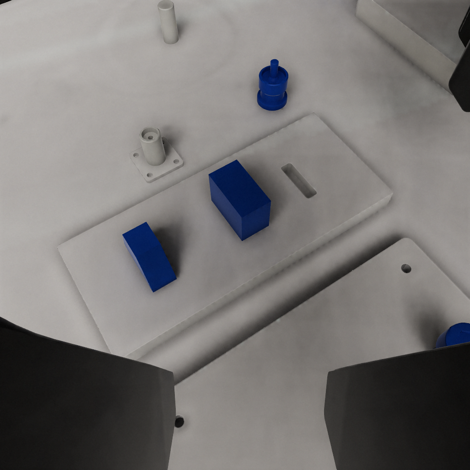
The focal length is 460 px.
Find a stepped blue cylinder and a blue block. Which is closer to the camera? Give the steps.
Stepped blue cylinder: pixel (274, 97), depth ≈ 19.9 cm
Blue block: pixel (149, 255), depth ≈ 14.4 cm
Comparison: 14.4 < 19.9
Answer: blue block
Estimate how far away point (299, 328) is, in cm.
14.7
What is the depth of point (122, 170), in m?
0.190
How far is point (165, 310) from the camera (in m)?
0.151
